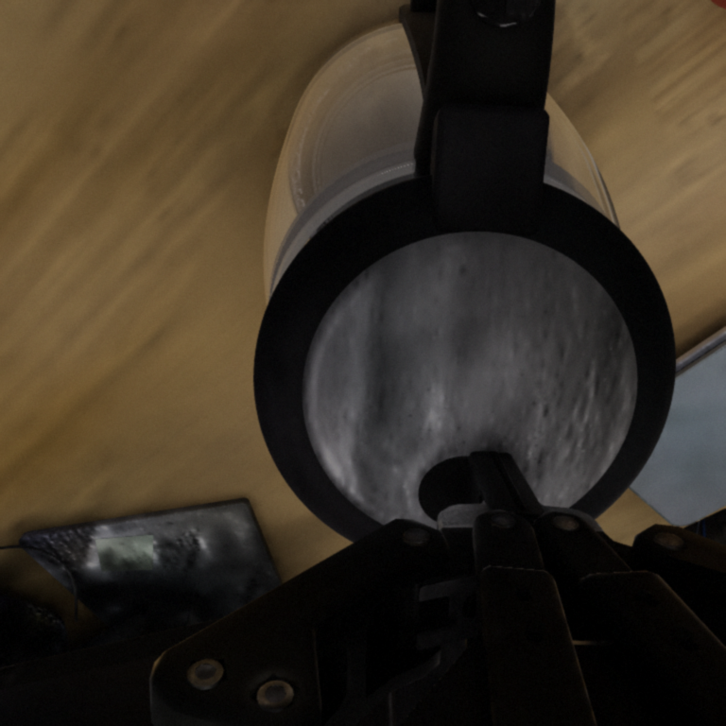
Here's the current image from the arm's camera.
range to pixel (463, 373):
15.6 cm
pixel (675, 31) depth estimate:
34.5 cm
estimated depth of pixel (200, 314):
45.4 cm
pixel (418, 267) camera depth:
15.4 cm
